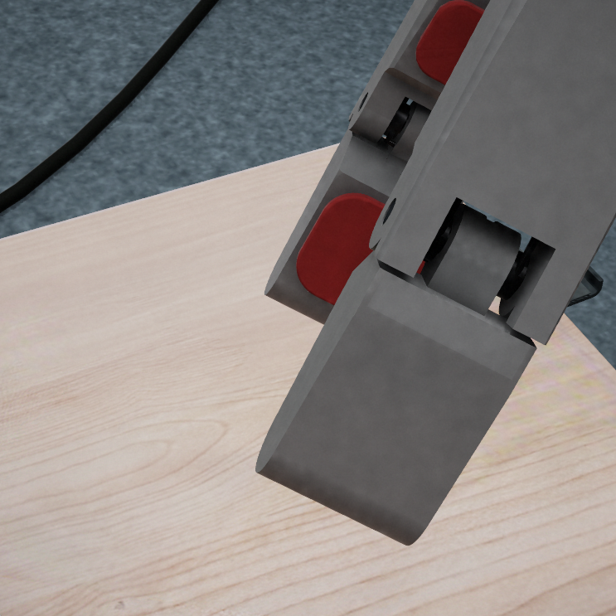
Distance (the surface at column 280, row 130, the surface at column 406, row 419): 57.0 in
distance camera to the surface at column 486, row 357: 12.8 in
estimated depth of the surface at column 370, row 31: 75.0 in
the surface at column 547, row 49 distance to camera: 12.3 in
